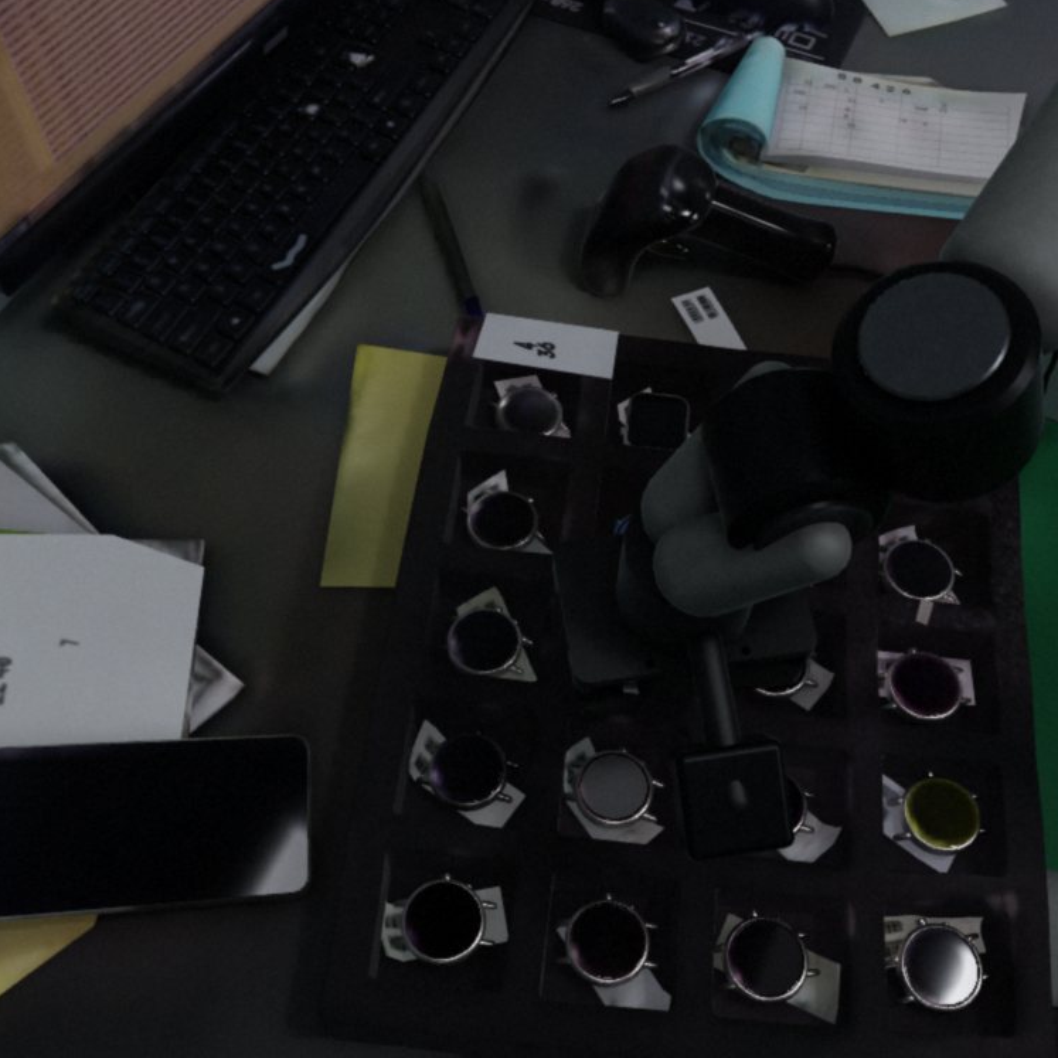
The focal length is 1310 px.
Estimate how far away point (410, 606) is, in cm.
68.5
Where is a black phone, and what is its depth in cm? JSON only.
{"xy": [206, 830], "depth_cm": 64.0}
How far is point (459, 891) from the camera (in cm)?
62.5
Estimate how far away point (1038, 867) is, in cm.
62.5
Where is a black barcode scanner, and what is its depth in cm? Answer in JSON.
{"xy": [639, 193], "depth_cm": 80.3}
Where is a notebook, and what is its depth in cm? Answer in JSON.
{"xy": [827, 116], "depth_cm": 93.0}
